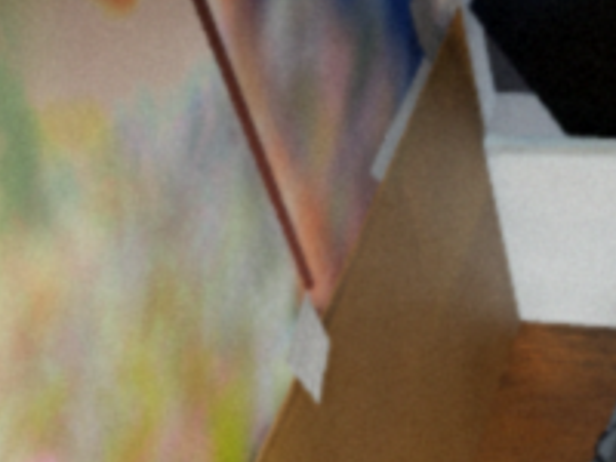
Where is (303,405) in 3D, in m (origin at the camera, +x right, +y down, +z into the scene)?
(-0.004, 0.170, 1.344)

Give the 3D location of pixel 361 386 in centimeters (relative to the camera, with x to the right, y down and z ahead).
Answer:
(5.8, 16.8, 147.7)

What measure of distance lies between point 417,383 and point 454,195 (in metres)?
0.232

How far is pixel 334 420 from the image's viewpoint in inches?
55.94

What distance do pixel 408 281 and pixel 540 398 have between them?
18.40 inches

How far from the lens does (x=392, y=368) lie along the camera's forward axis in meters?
1.554

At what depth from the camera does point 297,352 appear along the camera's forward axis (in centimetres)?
130.6

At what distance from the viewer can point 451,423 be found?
1783 mm

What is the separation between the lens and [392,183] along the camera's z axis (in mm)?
1472

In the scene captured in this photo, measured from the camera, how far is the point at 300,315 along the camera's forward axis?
130.0 cm

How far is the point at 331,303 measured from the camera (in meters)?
1.368

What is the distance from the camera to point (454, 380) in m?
1.768

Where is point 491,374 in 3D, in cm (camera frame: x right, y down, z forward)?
(25.8, 20.2, 192.0)

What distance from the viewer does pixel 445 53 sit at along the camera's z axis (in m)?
1.565

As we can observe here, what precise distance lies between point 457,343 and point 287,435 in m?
0.487

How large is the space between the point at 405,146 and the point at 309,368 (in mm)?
291
